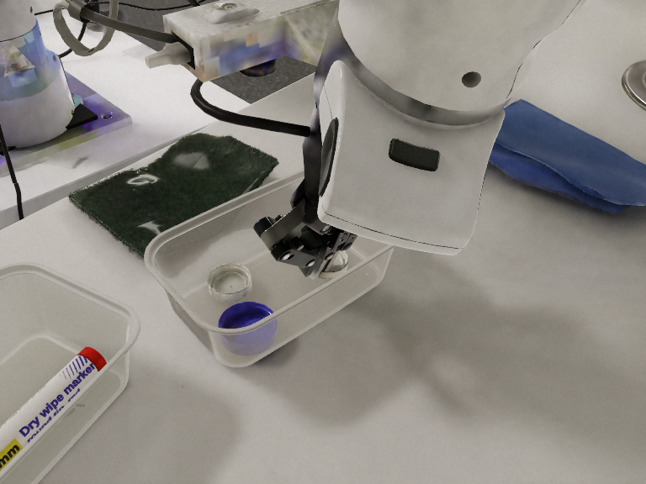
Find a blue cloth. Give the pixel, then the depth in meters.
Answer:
[590, 175], 0.552 meters

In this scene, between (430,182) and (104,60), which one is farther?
(104,60)

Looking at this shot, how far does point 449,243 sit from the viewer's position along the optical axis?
0.813 ft

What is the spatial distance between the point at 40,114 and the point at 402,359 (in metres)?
0.64

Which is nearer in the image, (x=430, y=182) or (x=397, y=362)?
(x=430, y=182)

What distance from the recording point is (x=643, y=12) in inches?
36.39

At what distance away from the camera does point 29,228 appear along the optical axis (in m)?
0.50

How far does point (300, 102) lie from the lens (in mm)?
672

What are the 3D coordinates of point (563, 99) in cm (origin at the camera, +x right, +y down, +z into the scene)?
(27.8, -16.5, 70.3)

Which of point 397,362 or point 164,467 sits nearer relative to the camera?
point 164,467

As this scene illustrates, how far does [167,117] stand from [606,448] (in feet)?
2.49

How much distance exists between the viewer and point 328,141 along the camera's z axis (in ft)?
0.85

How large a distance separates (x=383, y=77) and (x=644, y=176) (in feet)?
1.44

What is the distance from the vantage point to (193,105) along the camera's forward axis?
0.96 metres

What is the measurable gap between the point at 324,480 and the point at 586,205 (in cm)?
35.8

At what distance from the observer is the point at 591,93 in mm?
717

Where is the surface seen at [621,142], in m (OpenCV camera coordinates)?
(0.313, -0.105, 0.637)

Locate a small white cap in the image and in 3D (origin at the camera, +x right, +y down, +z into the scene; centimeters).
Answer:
[221, 282], at (-7.6, 3.1, 45.4)

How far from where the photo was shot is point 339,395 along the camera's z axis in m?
0.39
